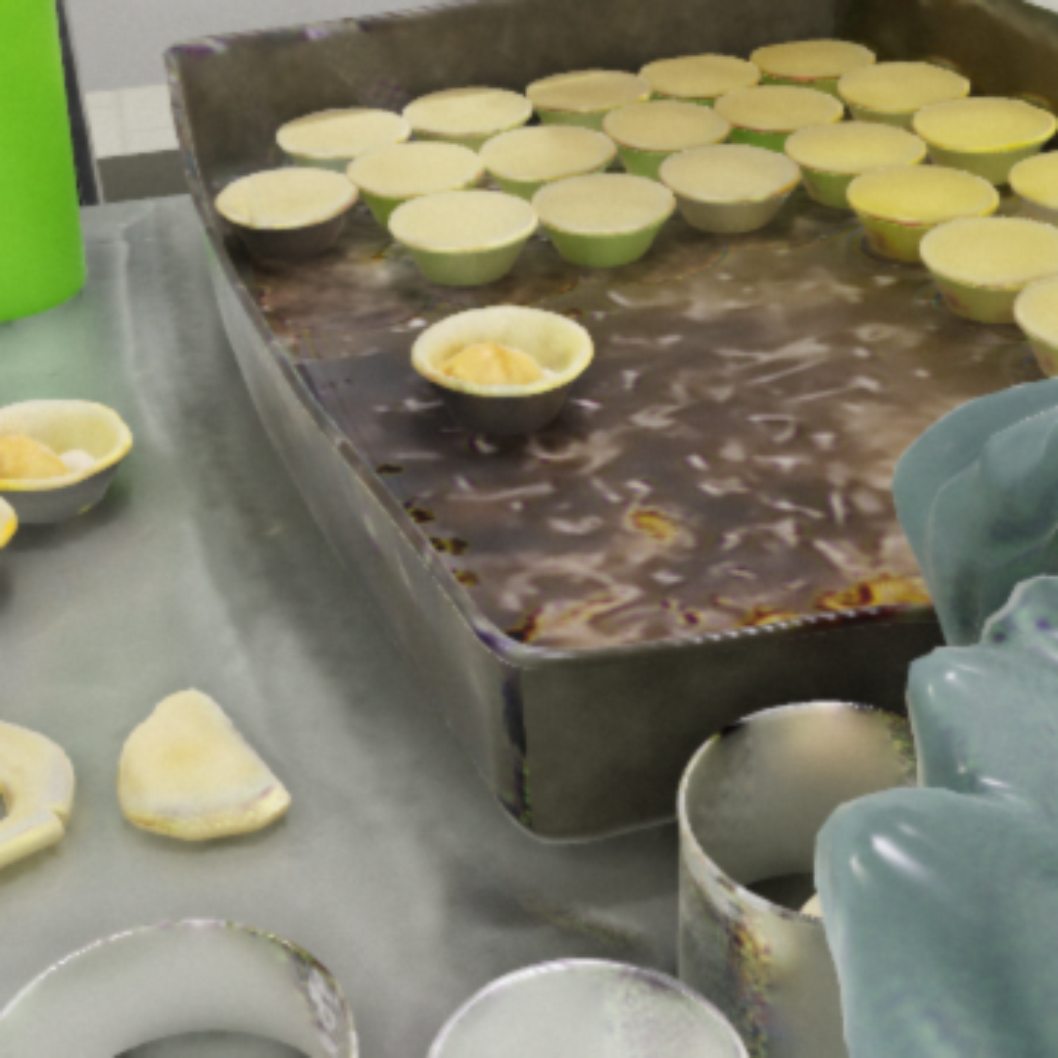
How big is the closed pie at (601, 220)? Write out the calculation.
Actual size ≈ 4.5 cm
Endpoints: (537, 220), (666, 220)
Size in pixels = 666 − 537 = 129 px
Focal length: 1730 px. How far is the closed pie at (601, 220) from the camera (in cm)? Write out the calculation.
Distance from the camera = focal length × actual size ÷ size in pixels = 1730 × 4.5 ÷ 129 = 60.3 cm
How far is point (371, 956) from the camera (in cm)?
35.0
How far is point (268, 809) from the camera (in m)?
0.380
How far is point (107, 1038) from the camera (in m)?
0.329
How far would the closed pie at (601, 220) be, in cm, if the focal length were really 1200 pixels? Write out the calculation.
Distance from the camera = focal length × actual size ÷ size in pixels = 1200 × 4.5 ÷ 129 = 41.9 cm
